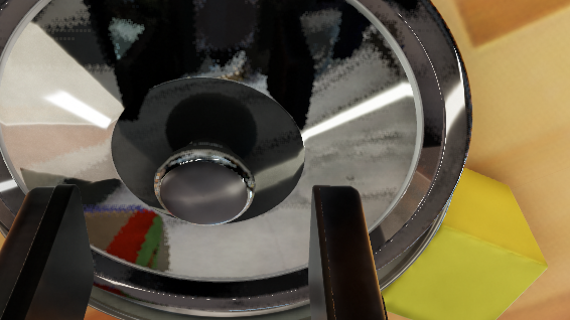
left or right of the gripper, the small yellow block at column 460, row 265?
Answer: Right
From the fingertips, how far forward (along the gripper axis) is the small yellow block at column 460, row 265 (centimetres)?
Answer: ~2.4 centimetres
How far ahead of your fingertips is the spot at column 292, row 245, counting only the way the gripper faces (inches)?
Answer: ~0.9 inches
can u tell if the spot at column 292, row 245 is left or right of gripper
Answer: Right
